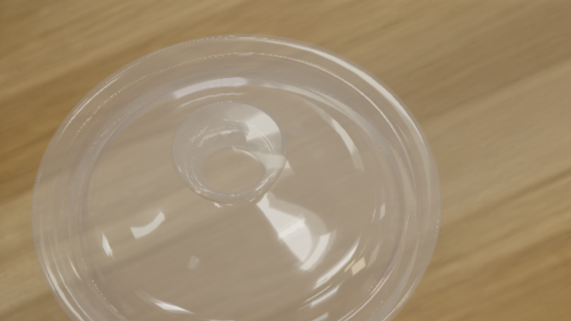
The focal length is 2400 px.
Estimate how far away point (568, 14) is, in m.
0.585
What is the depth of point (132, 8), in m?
0.590
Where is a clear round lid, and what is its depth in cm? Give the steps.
Location: (167, 191)
Edges: (30, 210), (441, 210)
Size in the image = 441 − 30 = 411 px
Physical size ≈ 9.3 cm
Depth = focal length × physical size / size in the image = 2400 × 9.3 / 411 = 54.3 cm
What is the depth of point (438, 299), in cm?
54.5
